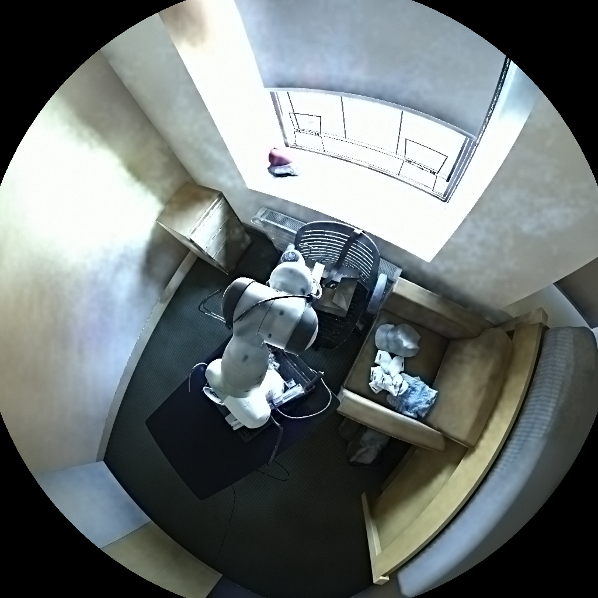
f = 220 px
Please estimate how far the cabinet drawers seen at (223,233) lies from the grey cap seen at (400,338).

approx. 149.0 cm

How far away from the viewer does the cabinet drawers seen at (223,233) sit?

approx. 166.5 cm

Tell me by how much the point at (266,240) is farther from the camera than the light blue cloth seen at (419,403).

approx. 106.9 cm

